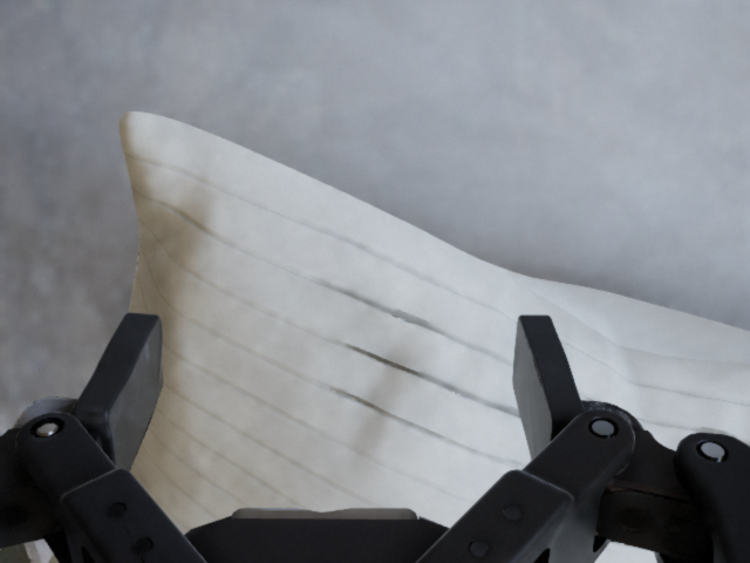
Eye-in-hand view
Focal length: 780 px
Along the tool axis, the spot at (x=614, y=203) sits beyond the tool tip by 0.138 m.
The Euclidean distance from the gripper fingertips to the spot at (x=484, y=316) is 0.049 m.
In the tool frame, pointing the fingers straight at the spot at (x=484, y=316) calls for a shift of 0.040 m right and 0.015 m down.
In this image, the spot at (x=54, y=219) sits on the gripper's left.
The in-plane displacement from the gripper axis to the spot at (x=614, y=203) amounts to 0.111 m right and 0.032 m down.
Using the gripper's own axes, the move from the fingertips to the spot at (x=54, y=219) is 0.130 m left, 0.040 m down and 0.138 m forward.
